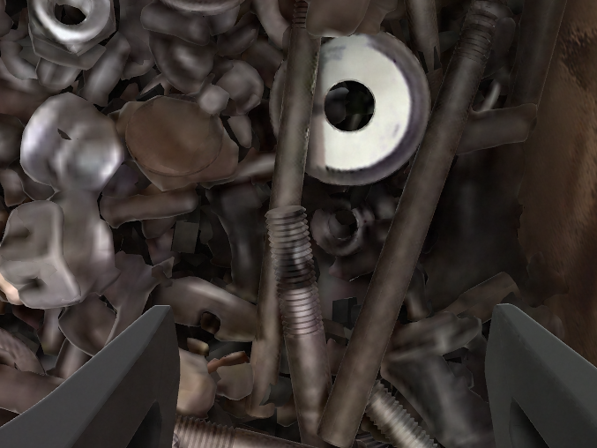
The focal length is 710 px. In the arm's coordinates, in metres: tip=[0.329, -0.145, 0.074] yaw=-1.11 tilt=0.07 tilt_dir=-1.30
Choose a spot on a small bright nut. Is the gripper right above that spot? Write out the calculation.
Small bright nut: pixel (73, 43)
Where the gripper would land: (308, 135)
Gap right in the image: about -0.049 m
Gap up in the image: about 0.029 m
Image right, in the arm's axes = (cos(yaw), sin(yaw)) = (cos(-1.11), sin(-1.11)) = (0.445, -0.896)
Image up, in the arm's axes = (-sin(yaw), cos(yaw)) = (0.896, 0.445)
Move = gap right * image right + gap up * image up = -0.049 * (0.445, -0.896) + 0.029 * (0.896, 0.445) = (0.004, 0.057) m
New position = tip + move = (0.329, -0.145) + (0.004, 0.057) = (0.333, -0.088) m
Length of the move = sqrt(0.004^2 + 0.057^2) = 0.057 m
Lined up (within 0.02 m)? 0.057 >= 0.02, so no
